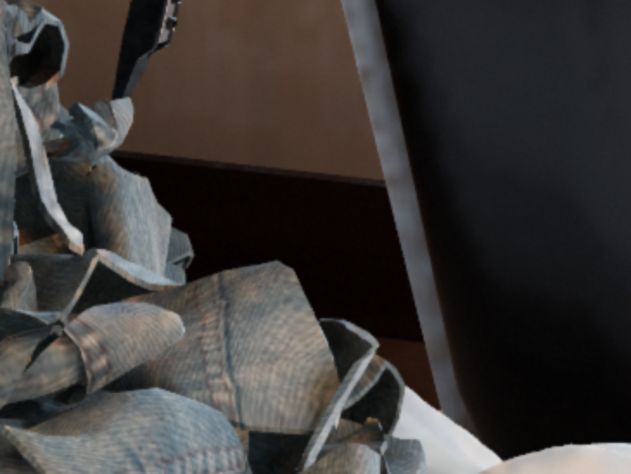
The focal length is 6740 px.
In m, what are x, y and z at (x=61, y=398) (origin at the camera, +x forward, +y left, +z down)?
(2.284, 0.086, 0.055)

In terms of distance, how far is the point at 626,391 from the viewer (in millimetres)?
2808

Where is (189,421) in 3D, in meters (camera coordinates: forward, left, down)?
(2.230, 0.042, 0.061)

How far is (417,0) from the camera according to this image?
2.749 m

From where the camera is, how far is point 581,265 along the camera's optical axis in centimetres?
278.1

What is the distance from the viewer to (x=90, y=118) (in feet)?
7.781

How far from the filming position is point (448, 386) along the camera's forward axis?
115.40 inches

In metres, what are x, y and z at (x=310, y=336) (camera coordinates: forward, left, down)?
(2.300, 0.002, 0.034)

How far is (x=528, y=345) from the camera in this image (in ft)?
9.260

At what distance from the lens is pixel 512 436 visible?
286.4 cm

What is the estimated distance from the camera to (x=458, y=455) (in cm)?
259.2

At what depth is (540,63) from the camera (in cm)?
273.1
